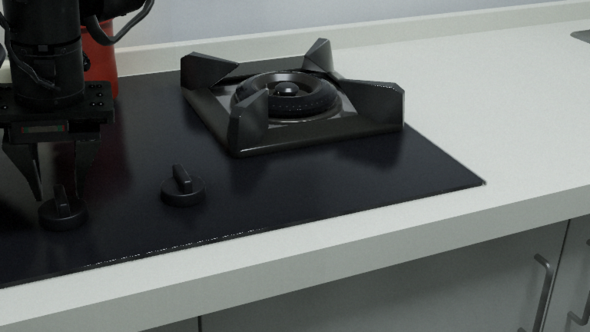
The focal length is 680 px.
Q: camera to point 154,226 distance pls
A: around 25.0 inches
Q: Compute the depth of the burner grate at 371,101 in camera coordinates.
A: around 32.3 inches
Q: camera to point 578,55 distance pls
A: around 44.5 inches
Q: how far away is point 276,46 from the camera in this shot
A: around 42.6 inches
